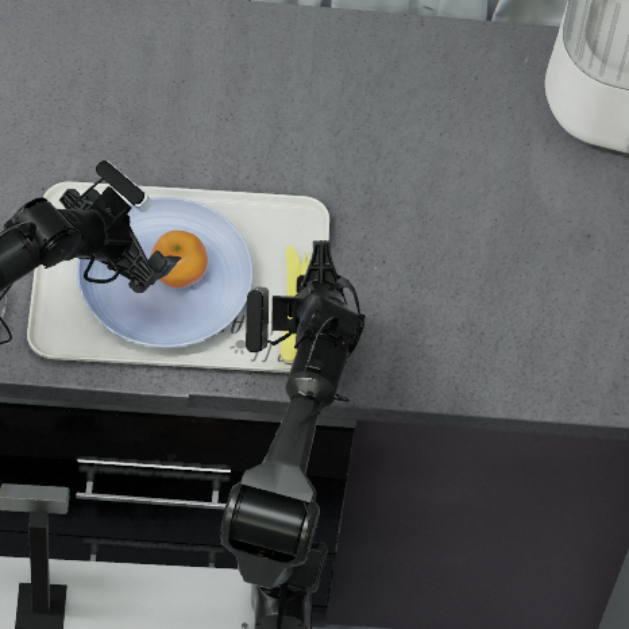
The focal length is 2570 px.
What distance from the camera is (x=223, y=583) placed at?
318.7 cm

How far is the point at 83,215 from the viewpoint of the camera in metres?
2.998

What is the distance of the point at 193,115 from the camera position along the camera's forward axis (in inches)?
133.97

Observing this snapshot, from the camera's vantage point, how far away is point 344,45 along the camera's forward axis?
3.475m

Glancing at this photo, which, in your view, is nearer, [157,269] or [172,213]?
[157,269]

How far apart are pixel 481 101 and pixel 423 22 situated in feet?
0.491

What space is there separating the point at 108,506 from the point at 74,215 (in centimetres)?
65.6

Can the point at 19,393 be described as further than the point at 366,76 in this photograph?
No

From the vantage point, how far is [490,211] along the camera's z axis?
3.355m

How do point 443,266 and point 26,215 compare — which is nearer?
point 26,215

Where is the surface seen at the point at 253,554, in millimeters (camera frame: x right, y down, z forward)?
(-66, 258, 2800)

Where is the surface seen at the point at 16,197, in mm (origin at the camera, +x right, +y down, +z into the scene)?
(-383, -151, 3323)

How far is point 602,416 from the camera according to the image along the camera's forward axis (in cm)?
321.3

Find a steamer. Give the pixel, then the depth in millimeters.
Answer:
[582,114], 3333 millimeters

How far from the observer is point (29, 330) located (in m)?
3.209

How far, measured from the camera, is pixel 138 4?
3.488 metres

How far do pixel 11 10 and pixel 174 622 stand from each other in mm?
879

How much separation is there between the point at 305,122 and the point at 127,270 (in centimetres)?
44.7
